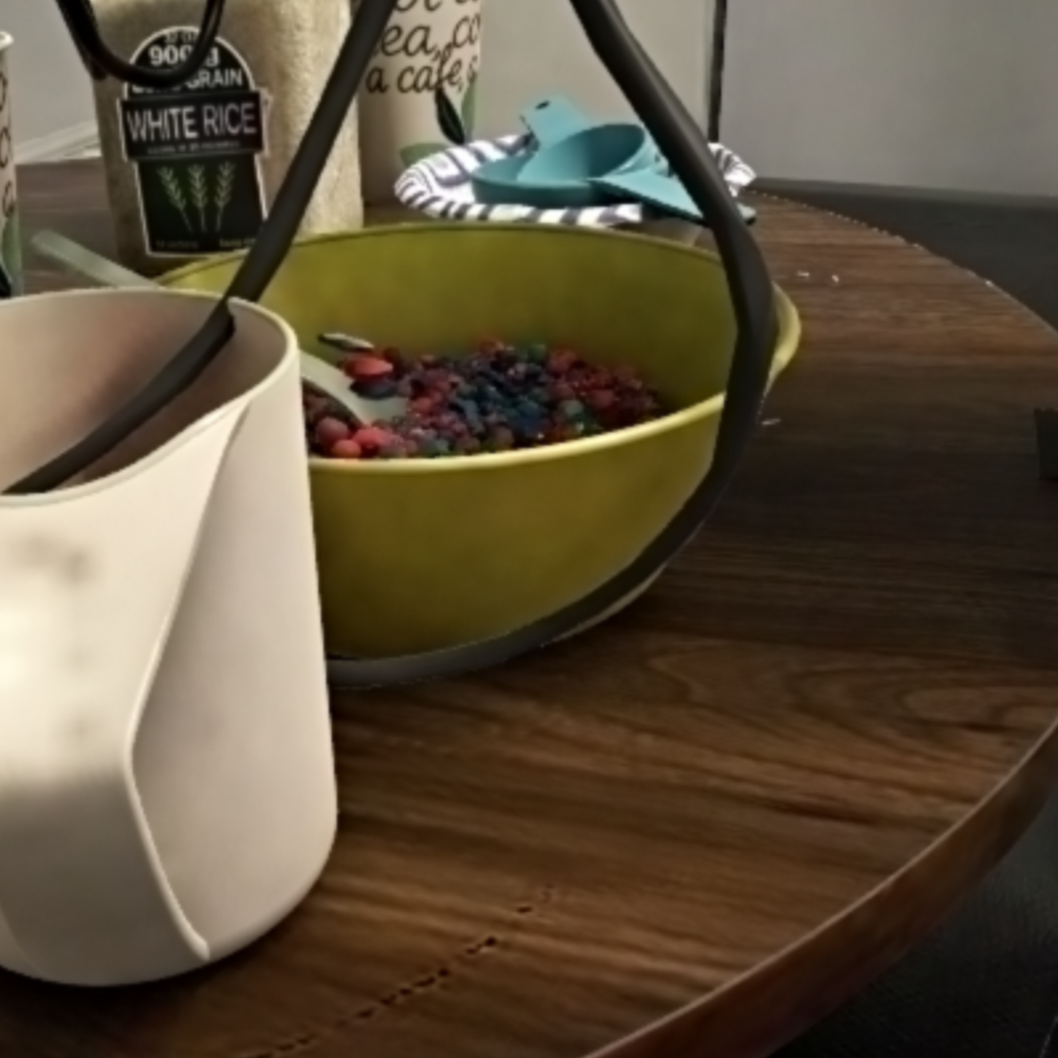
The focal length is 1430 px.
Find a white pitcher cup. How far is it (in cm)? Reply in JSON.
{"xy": [120, 624], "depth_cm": 19.2}
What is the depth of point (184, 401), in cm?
27.0
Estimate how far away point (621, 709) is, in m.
0.32
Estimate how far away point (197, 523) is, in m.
0.20
